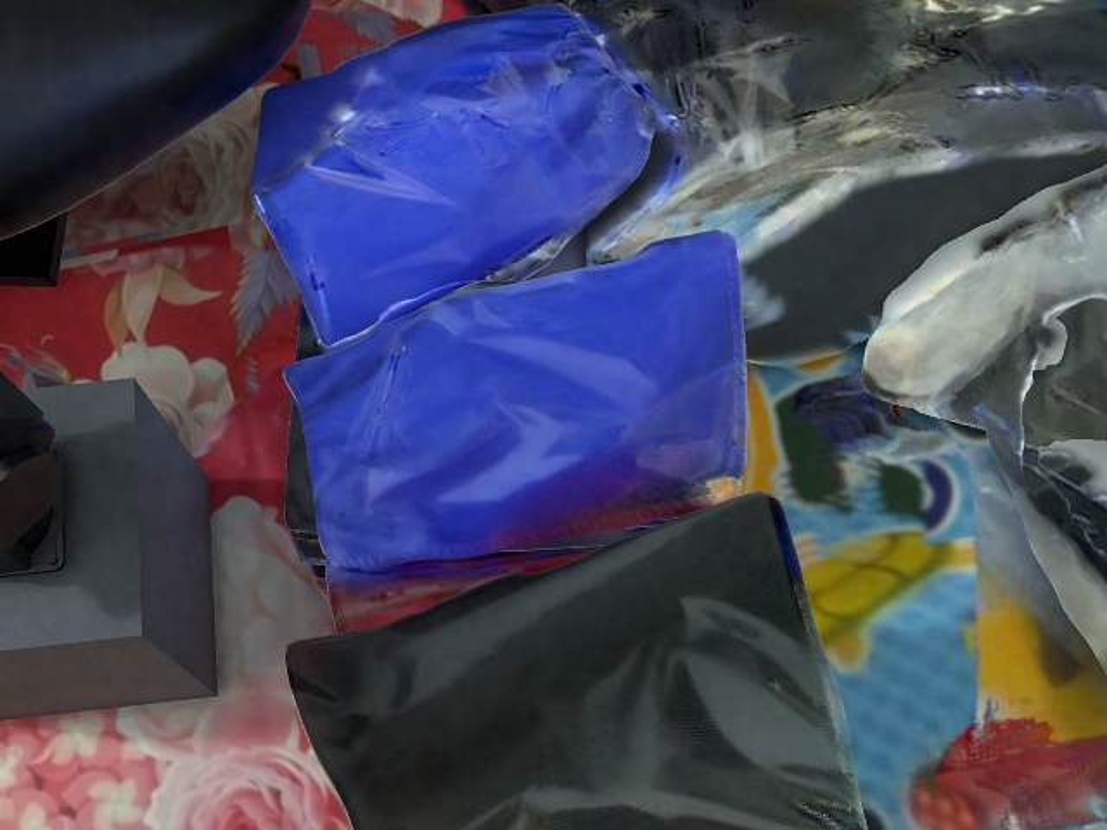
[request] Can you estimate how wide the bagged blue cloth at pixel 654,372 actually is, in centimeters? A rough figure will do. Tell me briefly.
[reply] Around 14 cm, I'd say.
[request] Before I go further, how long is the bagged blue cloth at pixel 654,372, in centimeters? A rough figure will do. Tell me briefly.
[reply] I'd put the bagged blue cloth at pixel 654,372 at 24 cm.
